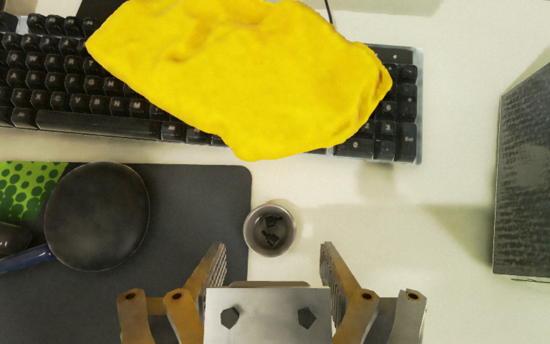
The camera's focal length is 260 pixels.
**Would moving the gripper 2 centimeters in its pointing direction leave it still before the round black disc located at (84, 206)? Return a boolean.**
true

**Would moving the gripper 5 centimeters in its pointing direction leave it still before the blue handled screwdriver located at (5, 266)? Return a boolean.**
false

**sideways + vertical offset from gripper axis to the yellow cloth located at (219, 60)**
4.5 centimeters left, then 14.1 centimeters up

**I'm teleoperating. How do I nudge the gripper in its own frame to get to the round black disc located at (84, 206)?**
15.0 centimeters left, then 2.4 centimeters up, then 3.2 centimeters forward

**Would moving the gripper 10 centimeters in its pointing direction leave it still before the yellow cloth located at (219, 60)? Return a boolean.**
false

